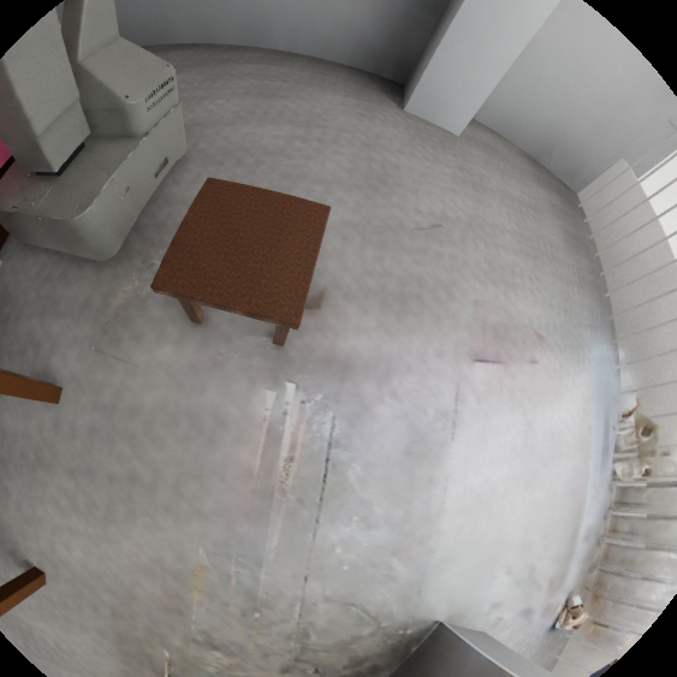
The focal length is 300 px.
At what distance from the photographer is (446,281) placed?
90.2 centimetres

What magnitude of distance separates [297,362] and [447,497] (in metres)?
0.559

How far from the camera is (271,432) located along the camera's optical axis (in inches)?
25.37

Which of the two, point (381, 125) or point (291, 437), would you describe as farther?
point (381, 125)

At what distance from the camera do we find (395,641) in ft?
1.779

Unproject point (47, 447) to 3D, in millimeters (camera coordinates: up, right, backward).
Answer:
(-277, -740, -459)

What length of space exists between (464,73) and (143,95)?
1316mm

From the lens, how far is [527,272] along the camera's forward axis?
1058mm

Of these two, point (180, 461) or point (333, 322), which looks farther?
point (333, 322)

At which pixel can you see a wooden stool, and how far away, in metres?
[274, 251], 0.484 metres

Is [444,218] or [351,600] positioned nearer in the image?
[351,600]

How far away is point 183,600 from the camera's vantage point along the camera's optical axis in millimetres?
455

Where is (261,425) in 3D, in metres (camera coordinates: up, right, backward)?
(-0.198, -0.175, -0.643)

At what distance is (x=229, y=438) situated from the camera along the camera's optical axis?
0.615m

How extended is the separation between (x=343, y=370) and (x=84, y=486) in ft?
2.407

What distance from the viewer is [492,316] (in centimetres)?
92.2

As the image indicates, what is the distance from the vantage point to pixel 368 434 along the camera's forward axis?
70.3cm

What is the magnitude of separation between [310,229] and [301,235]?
0.024 m
